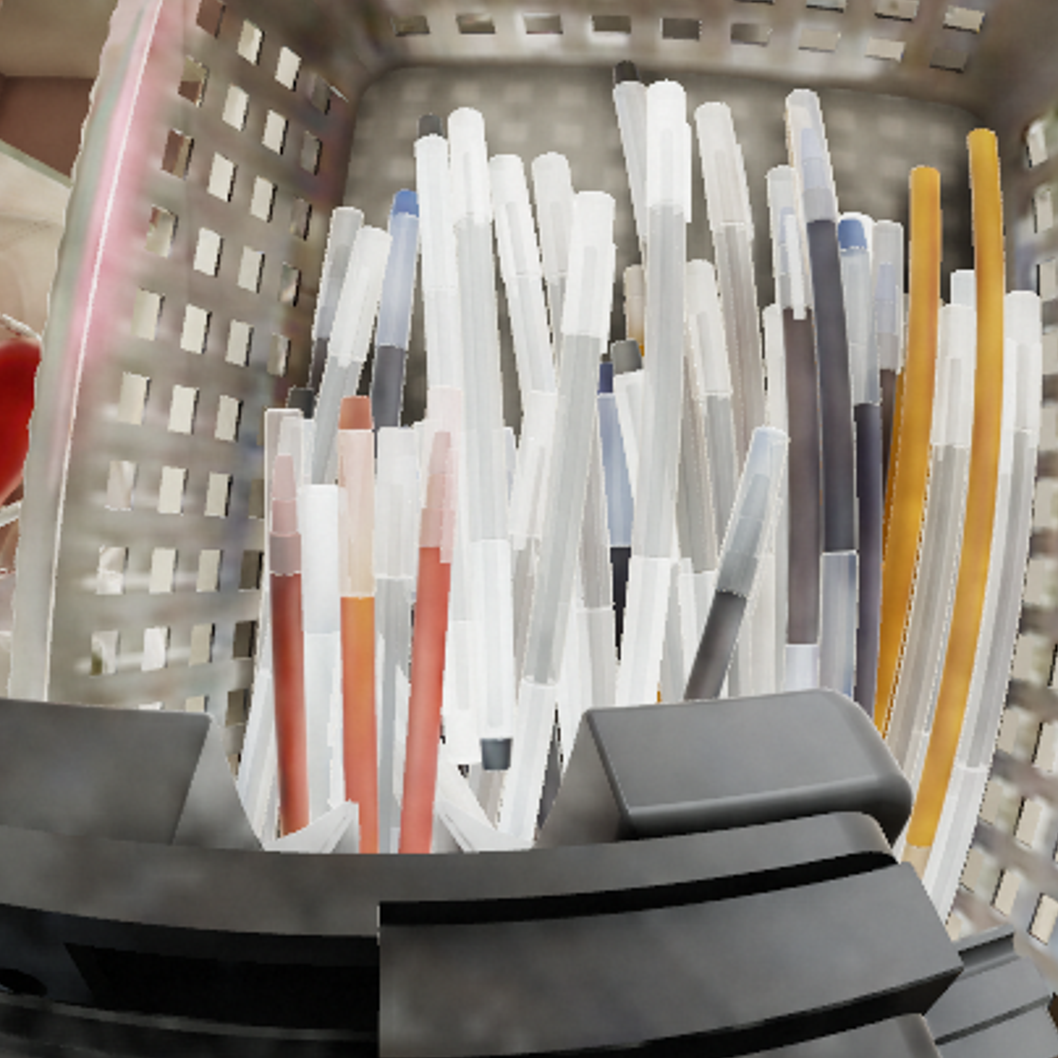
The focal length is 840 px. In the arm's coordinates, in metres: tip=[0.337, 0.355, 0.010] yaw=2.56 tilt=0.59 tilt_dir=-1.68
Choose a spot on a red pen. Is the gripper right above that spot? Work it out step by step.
Red pen: at (352, 522)
Going straight down, the gripper lands at: (410, 800)
Gap right in the picture ≈ -0.010 m
Gap up in the picture ≈ 0.058 m
Picture right, in the arm's axes = (cos(yaw), sin(yaw)) = (cos(2.56), sin(2.56)) = (-0.836, 0.549)
Picture up, in the arm's axes = (-sin(yaw), cos(yaw)) = (-0.549, -0.836)
Move = gap right × picture right + gap up × picture up = -0.010 × (-0.836, 0.549) + 0.058 × (-0.549, -0.836) = (-0.023, -0.054) m
Target = tip + move = (0.337, 0.355) + (-0.023, -0.054) = (0.314, 0.301) m
Length of the move = √((-0.023)² + (-0.054)²) = 0.059 m
Lined up (within 0.02 m)? 0.059 ≥ 0.02, so no
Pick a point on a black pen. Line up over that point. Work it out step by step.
Black pen: at (703, 679)
Going straight down, the gripper lands at: (410, 800)
Gap right in the picture ≈ 0.058 m
Gap up in the picture ≈ 0.027 m
Picture right, in the arm's axes = (cos(yaw), sin(yaw)) = (cos(2.56), sin(2.56)) = (-0.836, 0.549)
Picture up, in the arm's axes = (-sin(yaw), cos(yaw)) = (-0.549, -0.836)
Move = gap right × picture right + gap up × picture up = 0.058 × (-0.836, 0.549) + 0.027 × (-0.549, -0.836) = (-0.063, 0.009) m
Target = tip + move = (0.337, 0.355) + (-0.063, 0.009) = (0.274, 0.364) m
Length of the move = √((-0.063)² + 0.009²) = 0.064 m
Lined up before the move (within 0.02 m)? 0.064 ≥ 0.02, so no
